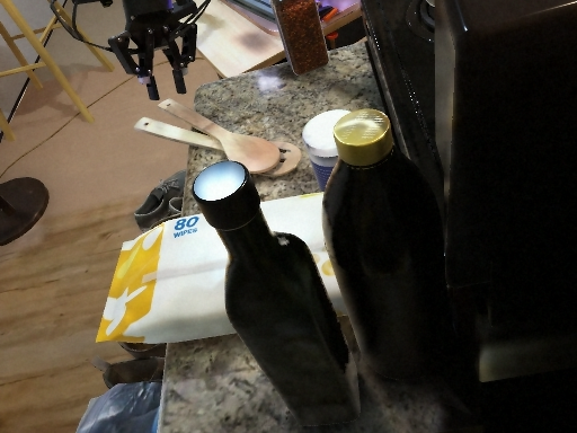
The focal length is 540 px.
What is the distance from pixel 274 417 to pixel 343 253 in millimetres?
204

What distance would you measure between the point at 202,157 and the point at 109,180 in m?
1.578

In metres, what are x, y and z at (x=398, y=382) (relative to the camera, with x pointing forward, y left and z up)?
(0.469, -0.095, -0.144)

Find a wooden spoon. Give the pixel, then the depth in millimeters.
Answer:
(256, 162), 681 millimeters

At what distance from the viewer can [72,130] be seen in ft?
8.331

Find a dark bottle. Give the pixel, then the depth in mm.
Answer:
(390, 324), 396 mm

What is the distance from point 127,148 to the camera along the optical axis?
2.324 metres

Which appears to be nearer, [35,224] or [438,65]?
[438,65]

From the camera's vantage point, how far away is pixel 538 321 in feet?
1.113

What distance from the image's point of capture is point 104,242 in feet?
6.452

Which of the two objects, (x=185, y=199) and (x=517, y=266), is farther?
(x=185, y=199)

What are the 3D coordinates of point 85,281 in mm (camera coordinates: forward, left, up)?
(1863, 701, -223)

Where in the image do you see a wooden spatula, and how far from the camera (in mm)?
(158, 126), 808 mm

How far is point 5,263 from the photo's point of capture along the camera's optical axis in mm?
2036

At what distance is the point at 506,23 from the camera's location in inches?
7.52

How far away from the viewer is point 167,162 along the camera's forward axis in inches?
85.97

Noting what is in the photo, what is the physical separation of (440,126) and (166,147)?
2.054 m

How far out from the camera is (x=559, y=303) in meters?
0.313

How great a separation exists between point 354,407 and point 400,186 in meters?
0.209
